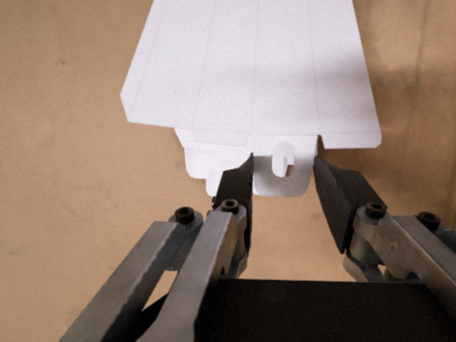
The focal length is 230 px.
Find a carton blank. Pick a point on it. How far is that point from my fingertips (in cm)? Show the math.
Where the fingertips would meet: at (282, 158), depth ≈ 13.4 cm
Carton blank: at (198, 40), depth ≈ 13.6 cm
Forward = object depth - fingertip depth = 13.6 - 13.4 = 0.2 cm
Right of the fingertips ≈ -4.8 cm
Down from the fingertips ≈ -6.9 cm
Total distance = √(forward² + right² + down²) = √(0.2² + (-4.8)² + (-6.9)²) = 8.4 cm
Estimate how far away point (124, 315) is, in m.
0.038
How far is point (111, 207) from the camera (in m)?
0.260
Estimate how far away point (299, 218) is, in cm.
25.7
